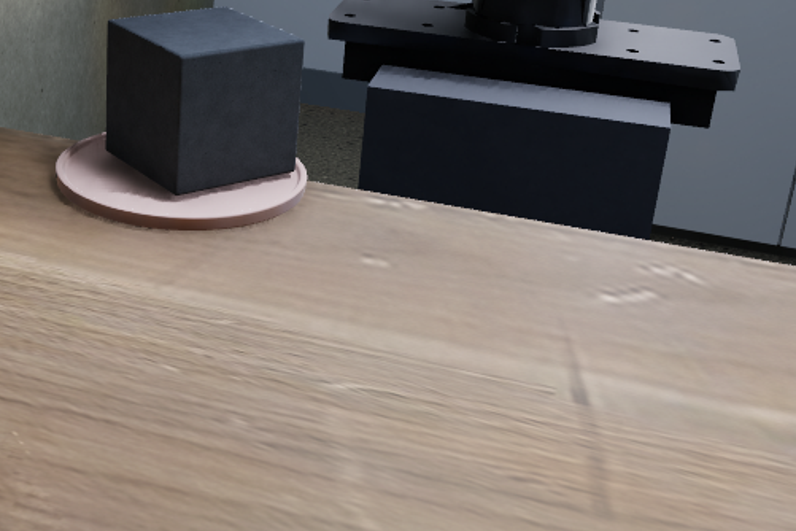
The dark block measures 7.3 cm across.
